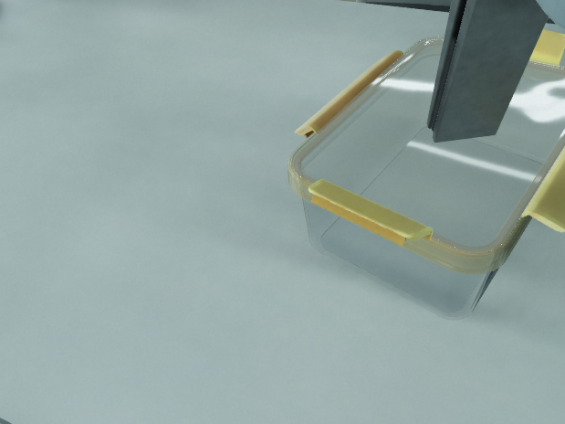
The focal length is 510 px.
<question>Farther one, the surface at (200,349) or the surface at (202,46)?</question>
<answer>the surface at (202,46)</answer>
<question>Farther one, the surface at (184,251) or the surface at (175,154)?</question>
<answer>the surface at (175,154)</answer>
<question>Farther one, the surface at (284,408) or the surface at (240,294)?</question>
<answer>the surface at (240,294)</answer>
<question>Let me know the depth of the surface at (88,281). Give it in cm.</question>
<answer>35.4 cm</answer>
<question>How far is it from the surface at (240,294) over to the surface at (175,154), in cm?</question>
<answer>16.3 cm</answer>
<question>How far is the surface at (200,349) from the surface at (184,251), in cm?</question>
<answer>8.1 cm</answer>
